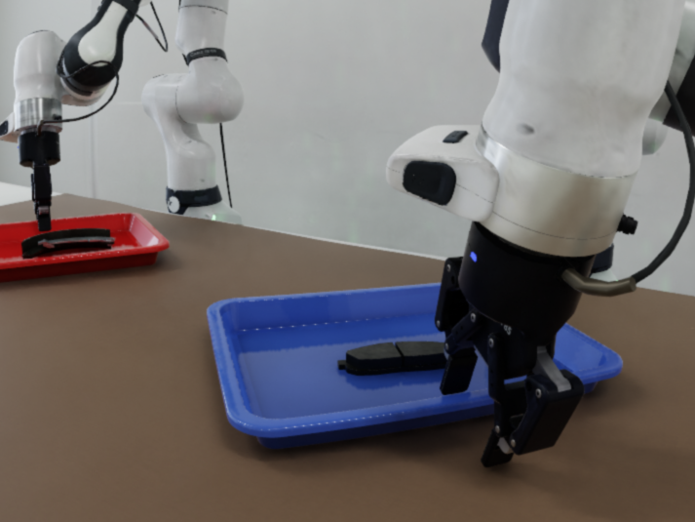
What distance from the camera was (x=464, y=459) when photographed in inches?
15.87

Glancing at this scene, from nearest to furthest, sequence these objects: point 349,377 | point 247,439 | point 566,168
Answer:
point 566,168 → point 247,439 → point 349,377

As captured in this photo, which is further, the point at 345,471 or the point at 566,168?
the point at 345,471

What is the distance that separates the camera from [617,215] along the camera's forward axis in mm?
288

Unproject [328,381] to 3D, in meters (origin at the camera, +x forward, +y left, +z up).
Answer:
(0.515, 0.017, -0.103)

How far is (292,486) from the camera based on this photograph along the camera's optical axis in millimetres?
373

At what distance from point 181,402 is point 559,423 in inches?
11.64

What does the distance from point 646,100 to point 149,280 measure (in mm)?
676

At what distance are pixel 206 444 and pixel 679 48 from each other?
403 millimetres

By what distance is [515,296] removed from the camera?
315 millimetres

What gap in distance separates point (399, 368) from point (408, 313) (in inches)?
5.54

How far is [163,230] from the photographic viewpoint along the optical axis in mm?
1039

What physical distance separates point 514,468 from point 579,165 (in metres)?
0.226

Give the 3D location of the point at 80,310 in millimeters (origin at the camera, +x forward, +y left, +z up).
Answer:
(667, 315, -61)

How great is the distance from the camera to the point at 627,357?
553 mm

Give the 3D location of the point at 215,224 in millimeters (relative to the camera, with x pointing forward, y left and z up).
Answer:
(1083, 239, 64)

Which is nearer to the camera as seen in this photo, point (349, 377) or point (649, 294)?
point (349, 377)

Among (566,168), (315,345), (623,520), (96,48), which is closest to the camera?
(566,168)

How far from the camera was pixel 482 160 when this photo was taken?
0.293 meters

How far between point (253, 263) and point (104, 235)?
0.251 metres

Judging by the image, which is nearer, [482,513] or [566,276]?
[566,276]

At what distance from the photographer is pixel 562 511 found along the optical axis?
1.113ft

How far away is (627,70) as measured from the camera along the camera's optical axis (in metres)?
0.236
